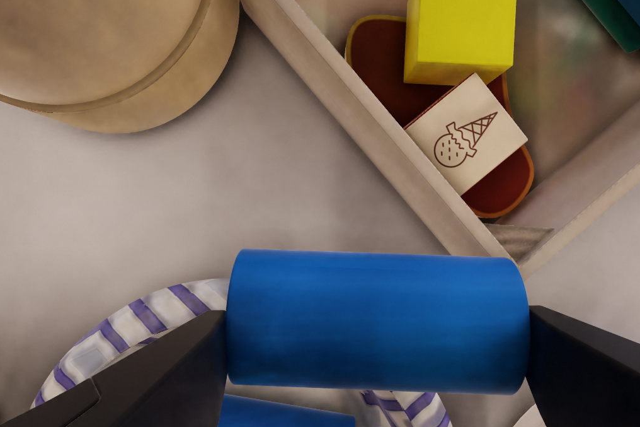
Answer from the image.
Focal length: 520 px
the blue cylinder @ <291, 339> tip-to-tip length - 0.06 metres.
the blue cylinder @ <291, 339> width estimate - 0.03 metres.
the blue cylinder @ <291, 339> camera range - 0.10 metres.
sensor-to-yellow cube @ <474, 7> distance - 0.16 metres.
